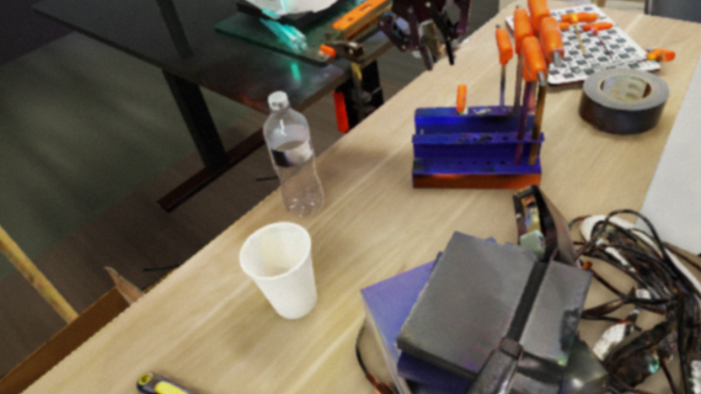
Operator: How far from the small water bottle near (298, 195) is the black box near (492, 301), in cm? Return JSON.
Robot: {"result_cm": 35.2}
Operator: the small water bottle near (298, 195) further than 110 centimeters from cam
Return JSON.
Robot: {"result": false}
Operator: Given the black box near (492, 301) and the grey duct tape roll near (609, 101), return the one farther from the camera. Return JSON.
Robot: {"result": "grey duct tape roll"}
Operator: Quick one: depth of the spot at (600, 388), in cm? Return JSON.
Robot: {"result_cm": 47.8}
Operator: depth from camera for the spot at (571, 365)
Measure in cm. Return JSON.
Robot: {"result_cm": 46.9}
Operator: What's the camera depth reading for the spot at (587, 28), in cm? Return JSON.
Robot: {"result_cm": 102.7}
